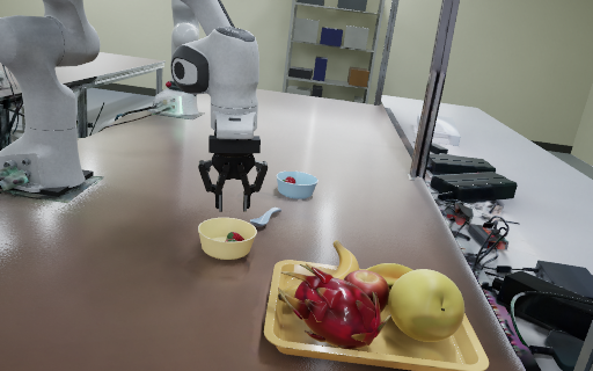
Input: distance from camera to the yellow bowl @ <217, 248> (centimeters)? Round it.
Output: 95 centimeters.
Input: how much deeper in the frame is the blue bowl @ <302, 187> than the large yellow-green fruit @ <424, 298>
Report lengths in centimeters. Round it.
Output: 59 centimeters.
Input: I want to know how far the large yellow-green fruit @ <424, 298> is from the yellow bowl @ <217, 248>. Report lengths in centimeters. Round it.
Output: 41 centimeters.
Input: Give me the direct distance from the blue bowl @ <302, 187> to the light blue spoon @ <258, 222>. Report lengths in centimeters. Round it.
Output: 21 centimeters.
Input: what depth is the red dragon fruit @ <352, 325> at
Report lengths in centimeters. Round it.
Output: 70 centimeters.
Input: Tell me whether the light blue spoon @ <258, 222> is closer to the camera than the point at <137, 175>. Write 1 for yes and 0 for no.
Output: 1
Input: How much further from the camera does the point at <156, 196> appear to be than the point at <33, 43> (centimeters)? Round it.
Output: 21 centimeters.
Input: Let me know the depth of the point at <308, 347>. Report lengths in centimeters. Round it.
Output: 69 centimeters.
